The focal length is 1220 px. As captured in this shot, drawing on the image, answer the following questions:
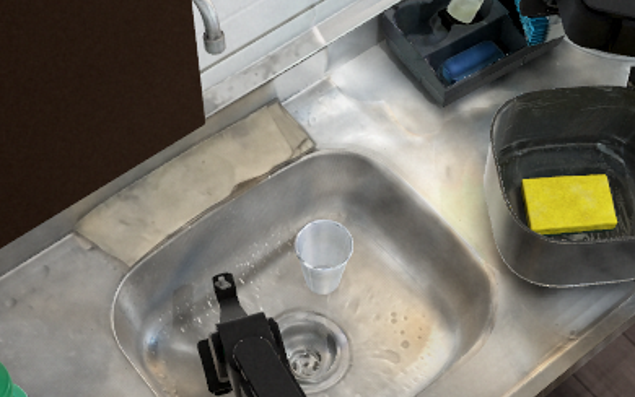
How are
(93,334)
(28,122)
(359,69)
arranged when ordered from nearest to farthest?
(28,122) < (93,334) < (359,69)

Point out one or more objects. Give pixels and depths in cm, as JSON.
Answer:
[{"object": "beige folded cloth", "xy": [157, 196], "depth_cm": 157.6}, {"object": "clear spray bottle", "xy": [468, 5], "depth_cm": 169.2}]

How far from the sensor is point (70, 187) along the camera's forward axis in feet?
2.990

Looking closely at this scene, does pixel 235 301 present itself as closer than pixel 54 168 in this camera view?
No

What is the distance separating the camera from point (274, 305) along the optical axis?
5.443 ft

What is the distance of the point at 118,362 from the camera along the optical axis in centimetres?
145.5

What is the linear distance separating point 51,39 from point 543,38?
94.6 cm

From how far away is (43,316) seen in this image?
1.488 meters

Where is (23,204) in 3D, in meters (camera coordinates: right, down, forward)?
(-0.211, 0.004, 0.887)

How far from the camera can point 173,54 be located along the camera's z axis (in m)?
0.880

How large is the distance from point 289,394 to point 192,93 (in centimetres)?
46.5

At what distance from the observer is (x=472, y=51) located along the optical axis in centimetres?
167.8

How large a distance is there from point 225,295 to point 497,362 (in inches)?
13.55

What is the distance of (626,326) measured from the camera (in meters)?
1.499

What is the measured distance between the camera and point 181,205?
5.151 ft

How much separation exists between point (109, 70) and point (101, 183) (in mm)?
118

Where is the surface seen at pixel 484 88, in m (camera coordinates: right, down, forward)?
(0.233, -0.153, 1.687)

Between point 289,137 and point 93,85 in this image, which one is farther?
point 289,137
